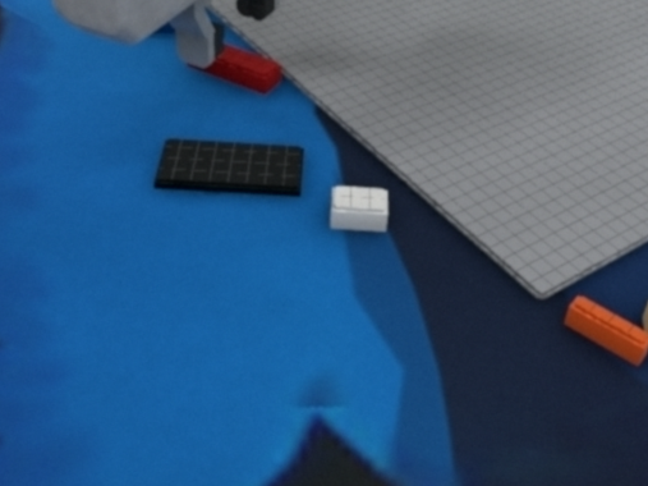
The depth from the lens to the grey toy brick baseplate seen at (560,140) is 44.4 centimetres.
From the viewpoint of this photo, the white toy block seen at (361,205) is 38.9 centimetres away.
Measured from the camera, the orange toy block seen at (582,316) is 35.3 centimetres away.
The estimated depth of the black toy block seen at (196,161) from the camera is 41.5 centimetres.
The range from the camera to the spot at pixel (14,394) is 32.6 centimetres.
